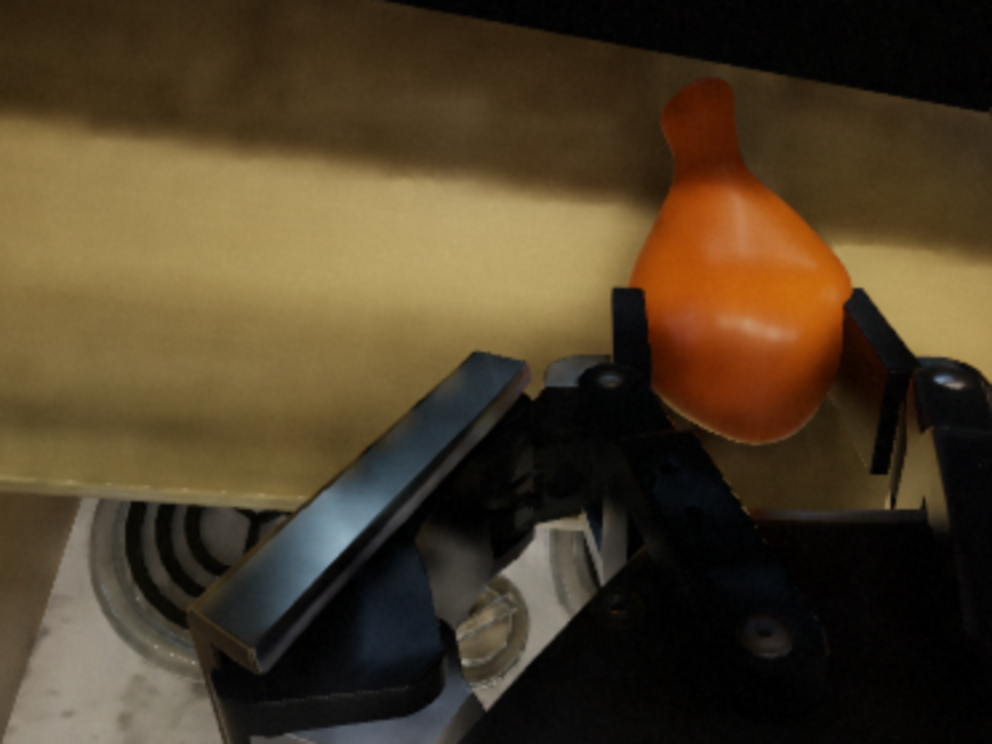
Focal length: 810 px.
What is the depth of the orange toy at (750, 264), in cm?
16.3
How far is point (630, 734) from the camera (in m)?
0.07
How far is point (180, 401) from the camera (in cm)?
15.3
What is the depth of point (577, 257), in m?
0.19
